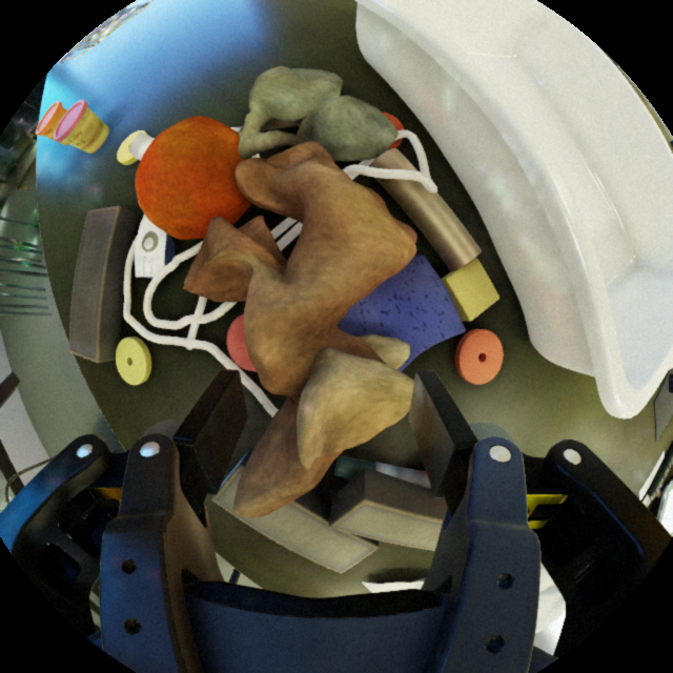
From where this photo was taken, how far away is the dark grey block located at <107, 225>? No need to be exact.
15cm
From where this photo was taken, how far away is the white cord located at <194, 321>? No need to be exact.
17cm
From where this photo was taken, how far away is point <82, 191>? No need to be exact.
17cm
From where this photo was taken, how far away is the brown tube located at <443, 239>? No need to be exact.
15cm
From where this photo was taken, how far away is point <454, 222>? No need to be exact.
15cm
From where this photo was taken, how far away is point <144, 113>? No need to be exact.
16cm
